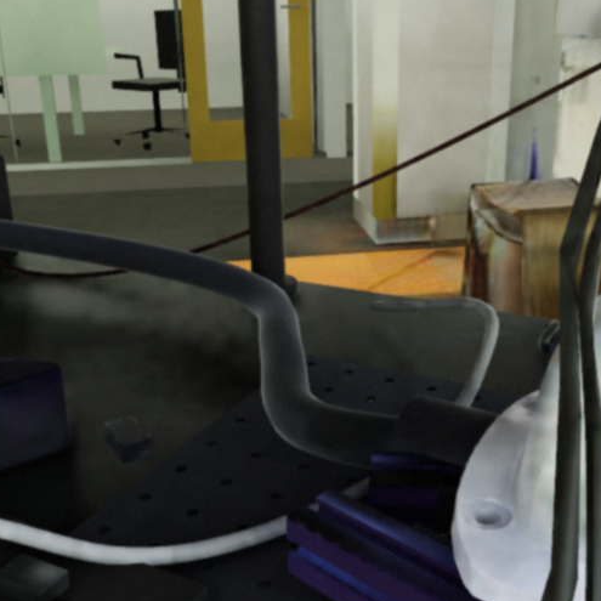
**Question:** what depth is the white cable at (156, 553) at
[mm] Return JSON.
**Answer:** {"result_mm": 304}

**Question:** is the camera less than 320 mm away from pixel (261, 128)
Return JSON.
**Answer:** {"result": false}

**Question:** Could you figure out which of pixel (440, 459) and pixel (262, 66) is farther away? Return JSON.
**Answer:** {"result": "pixel (262, 66)"}

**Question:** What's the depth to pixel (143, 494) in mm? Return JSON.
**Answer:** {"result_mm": 356}

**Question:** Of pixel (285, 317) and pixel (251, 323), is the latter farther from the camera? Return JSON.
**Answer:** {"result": true}

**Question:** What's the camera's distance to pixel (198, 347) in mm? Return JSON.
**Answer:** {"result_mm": 539}

